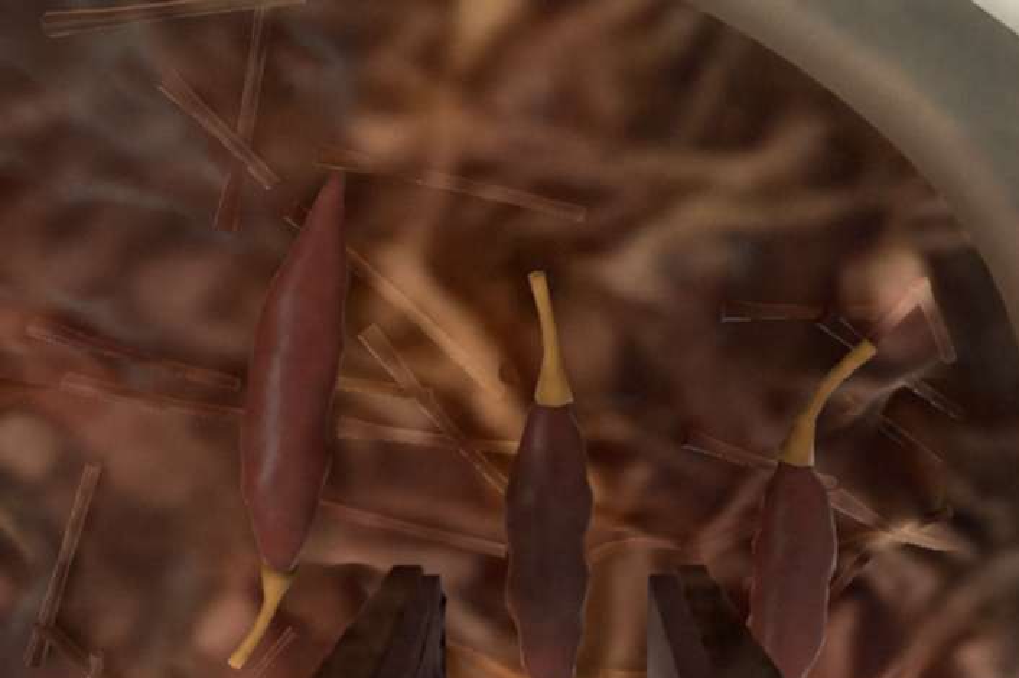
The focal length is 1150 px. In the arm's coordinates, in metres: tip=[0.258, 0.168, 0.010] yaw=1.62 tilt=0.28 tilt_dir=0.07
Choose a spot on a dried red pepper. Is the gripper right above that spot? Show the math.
Dried red pepper: pixel (544, 546)
Going straight down, the gripper lands at: (548, 608)
Gap right in the image ≈ -0.001 m
Gap up in the image ≈ 0.008 m
Image right, in the arm's axes = (cos(yaw), sin(yaw)) = (cos(1.62), sin(1.62)) = (-0.049, 0.999)
Image up, in the arm's axes = (-sin(yaw), cos(yaw)) = (-0.999, -0.049)
Move = gap right × image right + gap up × image up = -0.001 × (-0.049, 0.999) + 0.008 × (-0.999, -0.049) = (-0.008, -0.001) m
New position = tip + move = (0.258, 0.168) + (-0.008, -0.001) = (0.250, 0.167) m
Length of the move = √((-0.008)² + (-0.001)²) = 0.008 m
Lined up (within 0.02 m)? 0.008 < 0.02, so yes
